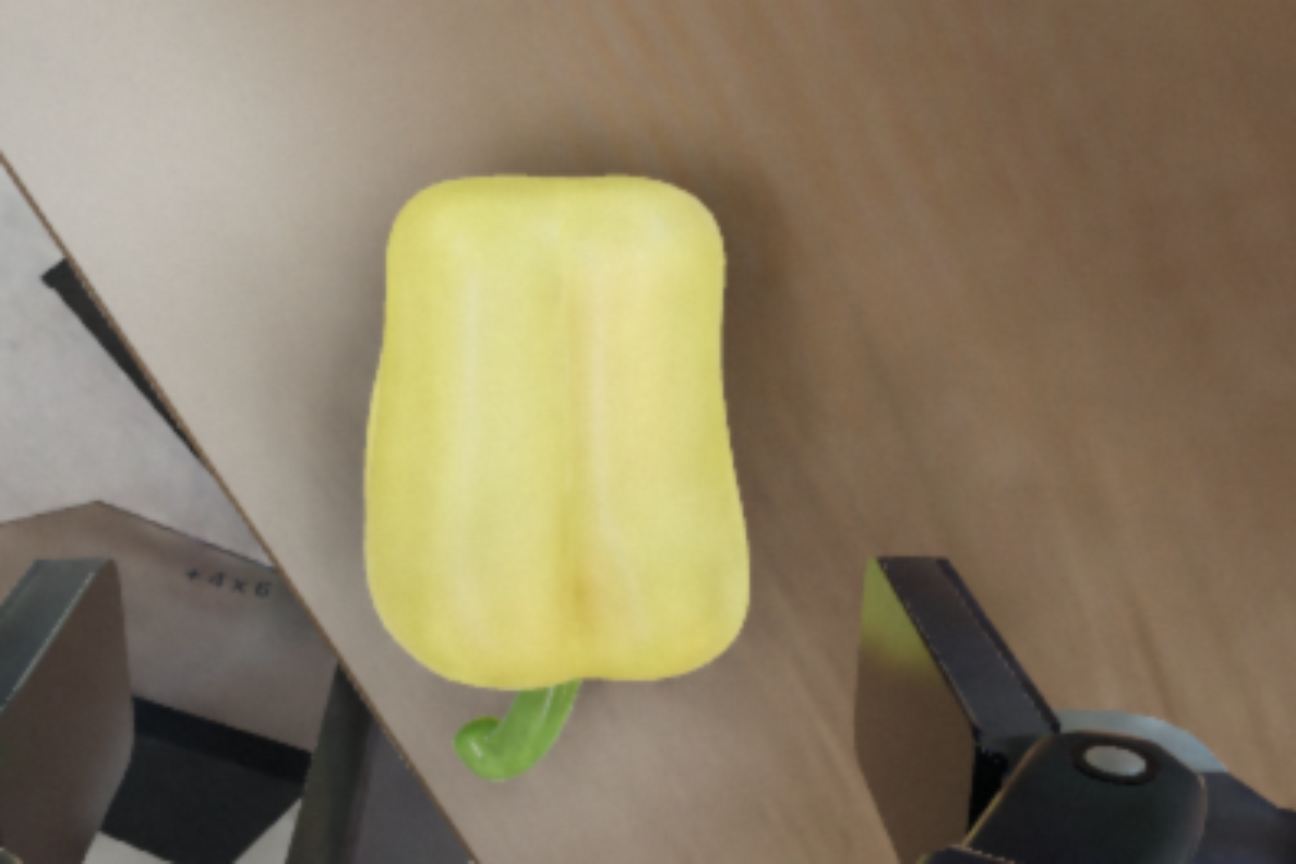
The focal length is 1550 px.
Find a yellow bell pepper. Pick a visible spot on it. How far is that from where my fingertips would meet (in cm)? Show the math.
Where the fingertips would meet: pixel (495, 621), depth ≈ 16.0 cm
Yellow bell pepper: pixel (544, 482), depth ≈ 16.6 cm
Ahead = object depth − fingertip depth = 16.6 − 16.0 = 0.6 cm
Right of the fingertips ≈ 0.5 cm
Down from the fingertips ≈ -1.4 cm
Distance = √(ahead² + right² + down²) = √(0.6² + 0.5² + (-1.4)²) = 1.6 cm
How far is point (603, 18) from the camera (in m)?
0.189
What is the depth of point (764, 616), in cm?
21.6
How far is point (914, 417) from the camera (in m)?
0.206
